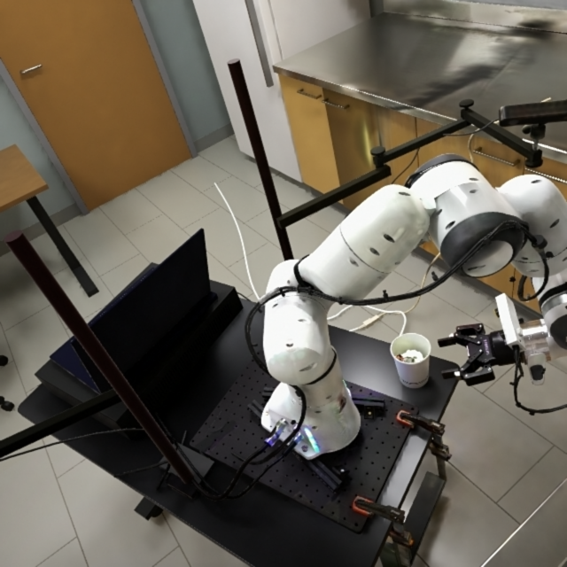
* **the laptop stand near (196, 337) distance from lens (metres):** 1.37
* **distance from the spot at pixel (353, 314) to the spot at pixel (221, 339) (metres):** 1.11
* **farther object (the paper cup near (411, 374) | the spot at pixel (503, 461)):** spot at pixel (503, 461)
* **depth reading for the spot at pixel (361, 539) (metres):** 0.97
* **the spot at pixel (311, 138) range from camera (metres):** 2.84
